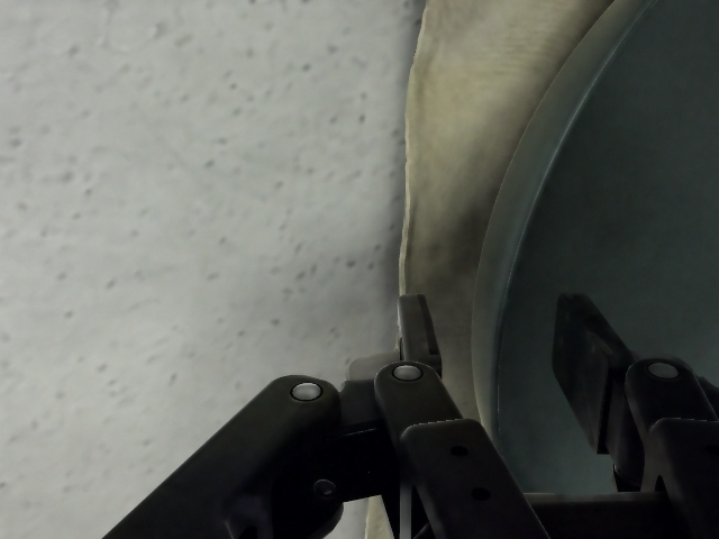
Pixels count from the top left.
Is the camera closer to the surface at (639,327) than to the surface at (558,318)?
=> no
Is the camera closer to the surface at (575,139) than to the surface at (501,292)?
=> no
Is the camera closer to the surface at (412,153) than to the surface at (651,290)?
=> yes
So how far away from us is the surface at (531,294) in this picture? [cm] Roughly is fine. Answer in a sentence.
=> That's 20 centimeters.
